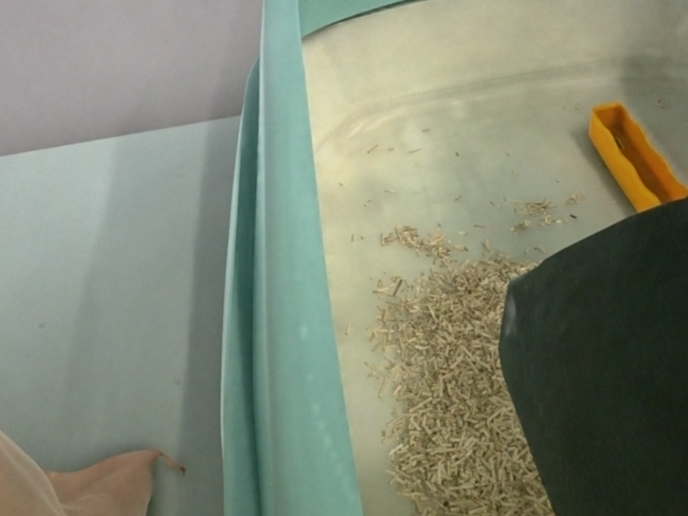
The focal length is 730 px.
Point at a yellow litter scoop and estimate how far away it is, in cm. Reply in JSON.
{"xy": [637, 160], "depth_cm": 43.7}
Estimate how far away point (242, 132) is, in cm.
36.4
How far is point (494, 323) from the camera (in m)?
0.359
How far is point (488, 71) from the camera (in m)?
0.496
